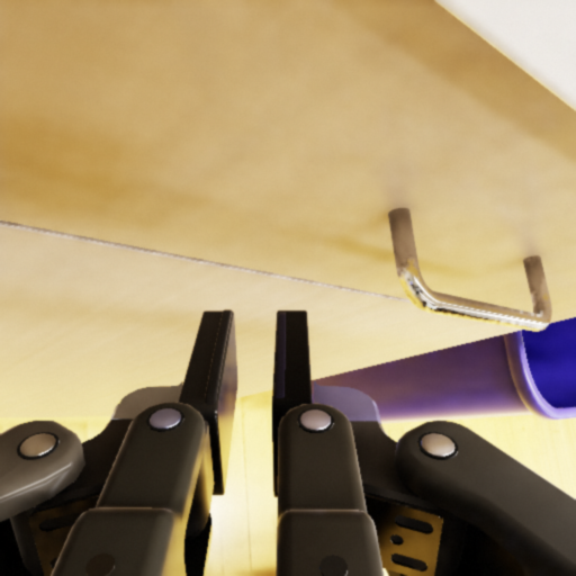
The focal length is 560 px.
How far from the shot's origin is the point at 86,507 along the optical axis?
8.4cm

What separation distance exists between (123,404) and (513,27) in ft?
0.281

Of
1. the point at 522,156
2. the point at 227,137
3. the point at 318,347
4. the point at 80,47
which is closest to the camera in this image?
the point at 80,47

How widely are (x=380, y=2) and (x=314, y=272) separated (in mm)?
161

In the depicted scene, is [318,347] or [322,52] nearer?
[322,52]

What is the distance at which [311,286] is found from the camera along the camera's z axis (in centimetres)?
28.3

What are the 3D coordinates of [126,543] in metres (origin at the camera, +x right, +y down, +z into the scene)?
(-0.018, 0.029, 0.063)

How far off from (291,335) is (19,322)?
0.231 meters

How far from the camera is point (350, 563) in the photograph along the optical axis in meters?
0.062

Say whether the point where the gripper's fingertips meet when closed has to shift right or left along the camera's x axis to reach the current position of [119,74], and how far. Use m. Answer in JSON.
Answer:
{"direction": "left", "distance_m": 0.029}

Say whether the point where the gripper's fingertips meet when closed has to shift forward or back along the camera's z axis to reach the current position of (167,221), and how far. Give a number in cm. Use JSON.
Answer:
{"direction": "forward", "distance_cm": 6.0}

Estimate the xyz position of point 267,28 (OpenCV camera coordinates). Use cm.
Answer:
(-0.4, -5.2, 11.3)

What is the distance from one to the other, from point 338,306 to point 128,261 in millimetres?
136

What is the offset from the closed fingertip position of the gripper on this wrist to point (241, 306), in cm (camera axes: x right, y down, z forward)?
(-1.8, -0.4, 17.2)

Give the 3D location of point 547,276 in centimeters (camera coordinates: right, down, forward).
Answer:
(13.9, -0.6, 30.2)

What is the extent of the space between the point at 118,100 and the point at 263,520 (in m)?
0.975

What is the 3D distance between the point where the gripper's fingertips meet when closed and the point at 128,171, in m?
0.067

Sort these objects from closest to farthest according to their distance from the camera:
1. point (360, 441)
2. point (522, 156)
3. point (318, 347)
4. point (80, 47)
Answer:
point (360, 441)
point (80, 47)
point (522, 156)
point (318, 347)

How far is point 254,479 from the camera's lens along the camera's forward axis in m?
1.006

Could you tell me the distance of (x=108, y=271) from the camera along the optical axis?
0.782ft

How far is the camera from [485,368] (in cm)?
79.7

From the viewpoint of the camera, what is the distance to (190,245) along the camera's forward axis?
0.219m

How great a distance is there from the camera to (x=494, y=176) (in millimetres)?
184

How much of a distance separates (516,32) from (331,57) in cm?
5.6

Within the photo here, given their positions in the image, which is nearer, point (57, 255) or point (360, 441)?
point (360, 441)

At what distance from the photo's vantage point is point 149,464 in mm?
80

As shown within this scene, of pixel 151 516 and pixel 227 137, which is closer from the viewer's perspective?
pixel 151 516
